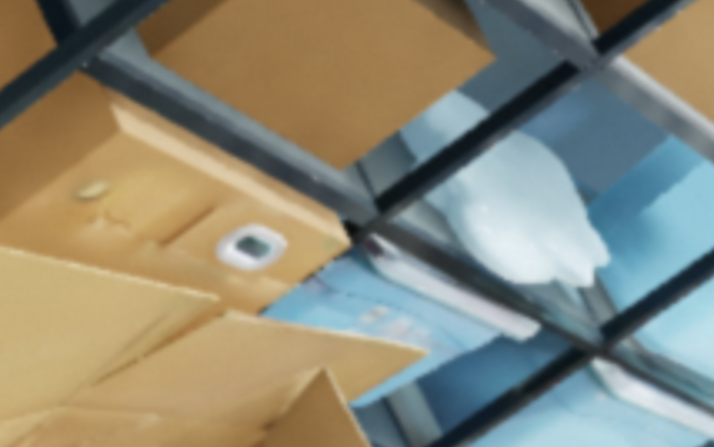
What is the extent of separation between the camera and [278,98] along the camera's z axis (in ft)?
12.47

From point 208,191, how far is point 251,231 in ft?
0.40

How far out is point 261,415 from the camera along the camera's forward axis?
411.8cm

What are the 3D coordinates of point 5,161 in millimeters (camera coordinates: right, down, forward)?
(-376, -66, 3620)

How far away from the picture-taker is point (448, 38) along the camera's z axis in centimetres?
384.3

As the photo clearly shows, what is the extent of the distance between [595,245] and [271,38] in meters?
0.88

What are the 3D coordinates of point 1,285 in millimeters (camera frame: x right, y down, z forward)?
(-350, 61, 3336)

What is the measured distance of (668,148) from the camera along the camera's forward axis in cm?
471.4

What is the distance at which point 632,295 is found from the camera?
469.8 cm

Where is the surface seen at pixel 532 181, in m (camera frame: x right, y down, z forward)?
(0.223, -0.053, 4.349)

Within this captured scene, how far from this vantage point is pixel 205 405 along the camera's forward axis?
156.47 inches

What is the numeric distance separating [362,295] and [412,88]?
0.40 m

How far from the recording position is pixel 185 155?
12.084 feet

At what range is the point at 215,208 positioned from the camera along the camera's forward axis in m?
3.79

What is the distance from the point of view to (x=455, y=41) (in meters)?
3.85
